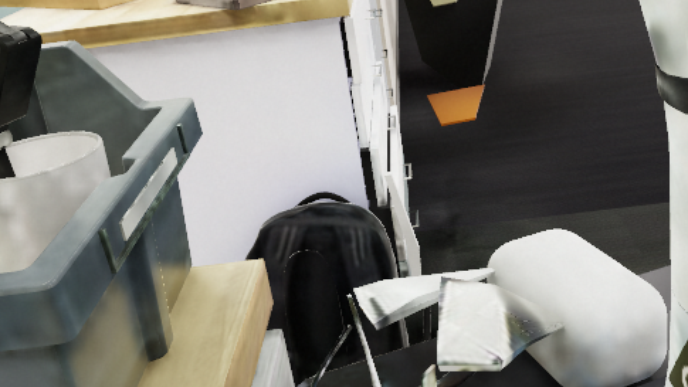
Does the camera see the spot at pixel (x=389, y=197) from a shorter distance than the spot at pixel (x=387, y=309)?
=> no
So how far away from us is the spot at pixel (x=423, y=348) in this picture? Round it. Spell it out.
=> sixty-seven centimetres
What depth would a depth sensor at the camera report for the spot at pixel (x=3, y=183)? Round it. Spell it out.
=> forty-six centimetres
